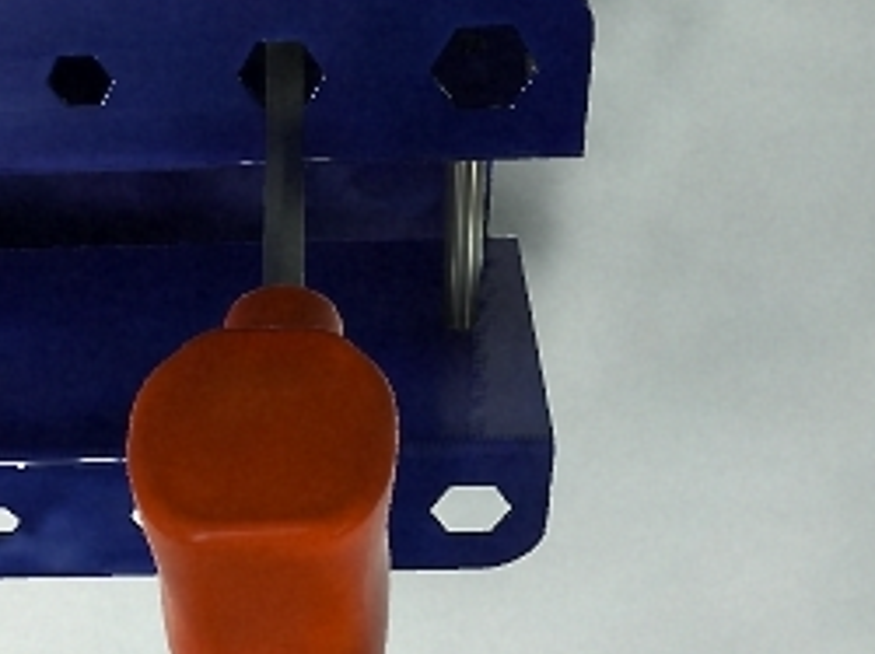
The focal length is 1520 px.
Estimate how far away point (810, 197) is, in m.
0.270
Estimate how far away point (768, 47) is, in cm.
25.0
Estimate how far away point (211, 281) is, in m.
0.227
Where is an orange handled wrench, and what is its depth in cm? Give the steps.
Pixel: (253, 575)
Edges: (126, 460), (395, 473)
Size in the image = sqrt((395 - 126)^2 + (473 - 460)^2) = 269 px
True size: about 1.9 cm
Depth = focal length * true size / size in the image = 1520 * 1.9 / 269 = 10.7 cm
